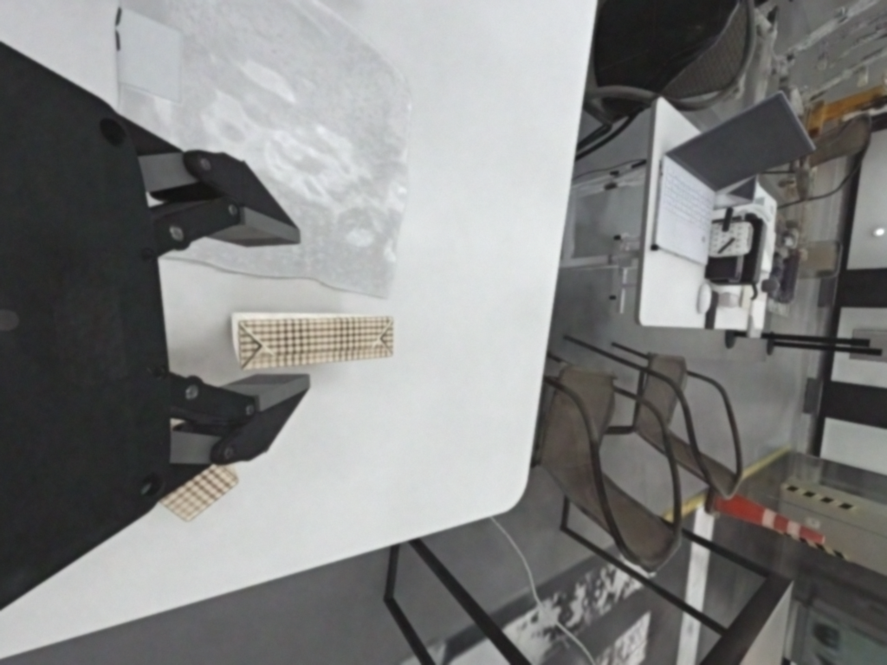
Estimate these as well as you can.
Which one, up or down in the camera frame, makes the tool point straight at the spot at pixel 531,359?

down

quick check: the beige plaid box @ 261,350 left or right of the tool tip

left

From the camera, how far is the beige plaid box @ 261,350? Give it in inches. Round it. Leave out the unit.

8

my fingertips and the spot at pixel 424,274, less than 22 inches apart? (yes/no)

yes

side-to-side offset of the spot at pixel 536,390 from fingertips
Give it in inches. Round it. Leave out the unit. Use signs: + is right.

7

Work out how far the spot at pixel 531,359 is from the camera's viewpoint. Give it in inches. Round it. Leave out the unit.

20

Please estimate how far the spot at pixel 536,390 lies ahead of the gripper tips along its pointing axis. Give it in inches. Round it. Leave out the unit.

15

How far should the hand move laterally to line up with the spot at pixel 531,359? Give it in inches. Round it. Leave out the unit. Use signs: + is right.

7

